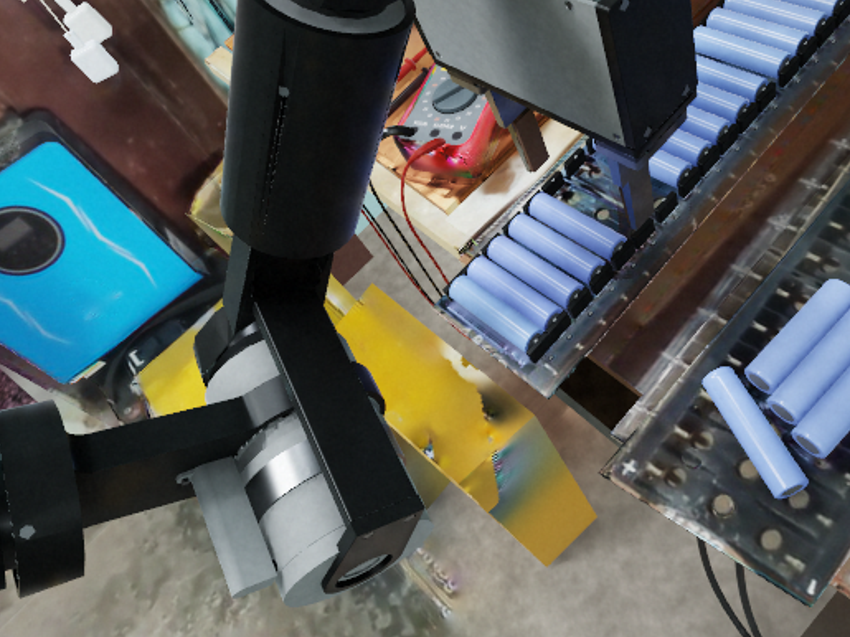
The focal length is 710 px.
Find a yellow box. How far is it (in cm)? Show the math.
Location: (446, 433)
Opposite edges: (429, 461), (498, 384)
Apparent size = sqrt((498 - 429)^2 + (461 - 384)^2) = 103 px
True size: about 11.4 cm
Distance = focal length * true size / apparent size = 710 * 11.4 / 103 = 78.6 cm
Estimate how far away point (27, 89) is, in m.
1.020
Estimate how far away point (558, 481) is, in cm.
92.3
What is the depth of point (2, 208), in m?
1.018
